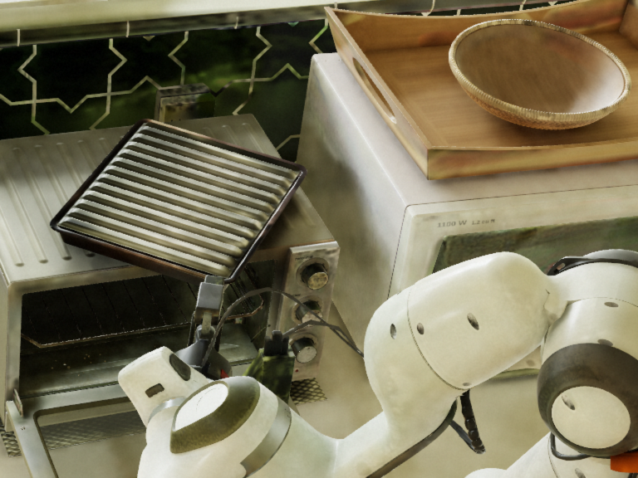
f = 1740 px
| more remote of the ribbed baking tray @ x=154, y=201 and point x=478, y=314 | the ribbed baking tray @ x=154, y=201 |
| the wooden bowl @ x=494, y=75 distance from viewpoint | 241 centimetres |
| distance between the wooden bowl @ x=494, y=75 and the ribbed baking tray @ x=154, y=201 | 55 centimetres |
